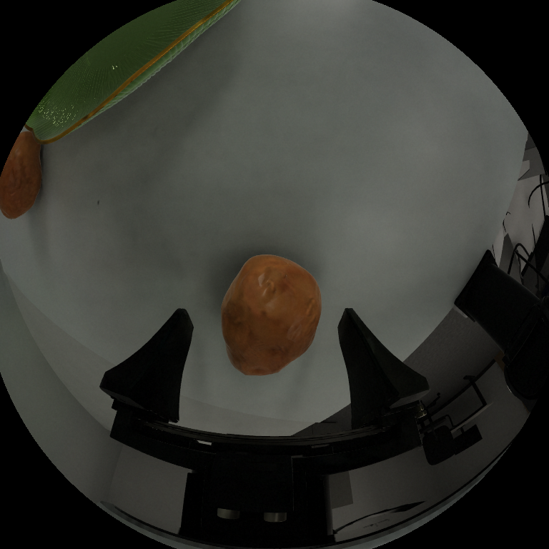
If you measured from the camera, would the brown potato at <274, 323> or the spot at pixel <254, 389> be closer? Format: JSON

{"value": "brown potato at <274, 323>"}

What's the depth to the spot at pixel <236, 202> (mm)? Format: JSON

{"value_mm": 124}

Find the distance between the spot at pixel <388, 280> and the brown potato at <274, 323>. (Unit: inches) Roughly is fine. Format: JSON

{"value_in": 4}

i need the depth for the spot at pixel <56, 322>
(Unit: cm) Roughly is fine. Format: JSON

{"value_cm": 20}

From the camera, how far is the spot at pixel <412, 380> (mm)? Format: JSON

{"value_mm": 64}

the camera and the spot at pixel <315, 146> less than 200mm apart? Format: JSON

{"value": true}

